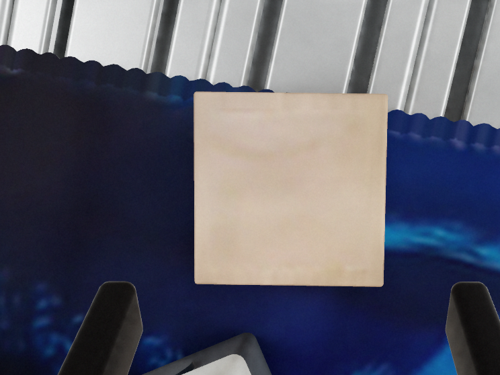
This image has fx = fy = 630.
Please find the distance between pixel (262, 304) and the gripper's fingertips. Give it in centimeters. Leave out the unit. 8.1
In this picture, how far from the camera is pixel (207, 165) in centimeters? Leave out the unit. 19.1
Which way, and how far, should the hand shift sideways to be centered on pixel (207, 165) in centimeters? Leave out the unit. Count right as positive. -2.7
